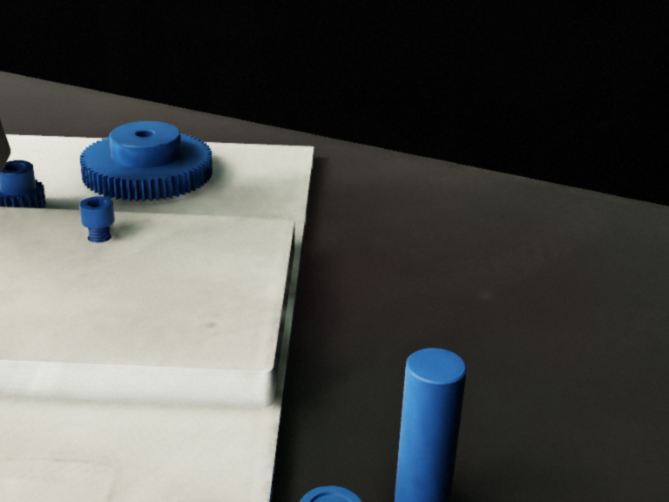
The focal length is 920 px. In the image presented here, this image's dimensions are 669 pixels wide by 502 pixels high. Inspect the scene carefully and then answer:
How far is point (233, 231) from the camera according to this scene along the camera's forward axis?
36.7cm

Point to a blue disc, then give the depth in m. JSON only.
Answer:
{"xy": [149, 153], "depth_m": 0.425}

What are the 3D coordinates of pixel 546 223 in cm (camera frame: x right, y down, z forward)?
(9.8, -1.3, 42.8)

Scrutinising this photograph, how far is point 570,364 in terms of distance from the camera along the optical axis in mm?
330

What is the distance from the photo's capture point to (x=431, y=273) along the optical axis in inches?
15.13

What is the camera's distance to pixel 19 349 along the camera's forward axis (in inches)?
11.51

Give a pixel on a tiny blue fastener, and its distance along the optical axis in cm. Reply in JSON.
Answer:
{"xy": [91, 212], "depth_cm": 34.7}

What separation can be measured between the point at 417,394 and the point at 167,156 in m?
0.230

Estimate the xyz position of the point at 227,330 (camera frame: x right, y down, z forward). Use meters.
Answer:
(-0.035, 0.026, 0.305)

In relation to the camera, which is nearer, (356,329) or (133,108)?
(356,329)

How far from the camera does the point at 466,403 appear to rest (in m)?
0.309

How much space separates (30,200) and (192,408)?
0.155 meters

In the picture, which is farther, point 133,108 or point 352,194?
point 133,108

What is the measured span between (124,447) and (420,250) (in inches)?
6.77

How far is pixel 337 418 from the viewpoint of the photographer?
0.300 meters

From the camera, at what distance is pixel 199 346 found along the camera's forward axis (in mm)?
297

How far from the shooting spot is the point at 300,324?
0.347 meters

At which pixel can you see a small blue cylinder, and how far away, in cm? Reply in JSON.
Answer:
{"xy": [420, 457], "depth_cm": 24.8}

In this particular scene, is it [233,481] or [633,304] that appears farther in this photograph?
[633,304]

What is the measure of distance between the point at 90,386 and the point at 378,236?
0.162 meters
